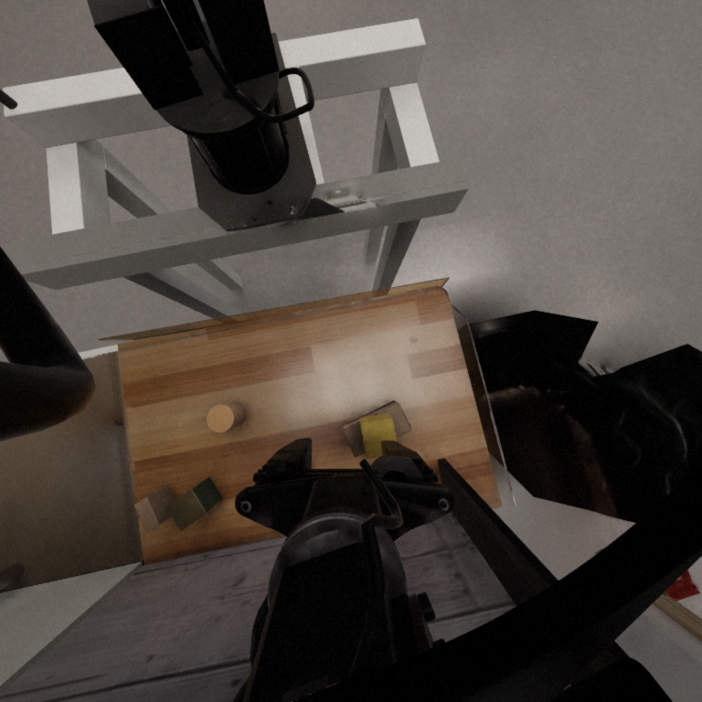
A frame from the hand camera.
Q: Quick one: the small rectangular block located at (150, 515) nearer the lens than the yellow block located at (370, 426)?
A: no
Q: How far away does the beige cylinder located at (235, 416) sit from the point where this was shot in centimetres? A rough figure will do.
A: Around 25 centimeters.
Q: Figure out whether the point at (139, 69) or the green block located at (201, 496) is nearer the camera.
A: The closer one is the point at (139, 69).
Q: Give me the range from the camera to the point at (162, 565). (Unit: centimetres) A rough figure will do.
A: Roughly 26 centimeters.
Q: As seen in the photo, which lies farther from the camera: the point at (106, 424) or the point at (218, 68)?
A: Probably the point at (106, 424).
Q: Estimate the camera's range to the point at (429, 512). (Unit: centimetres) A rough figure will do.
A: Maybe 11 centimeters.
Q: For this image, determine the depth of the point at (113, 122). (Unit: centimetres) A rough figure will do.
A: It's about 32 centimeters away.
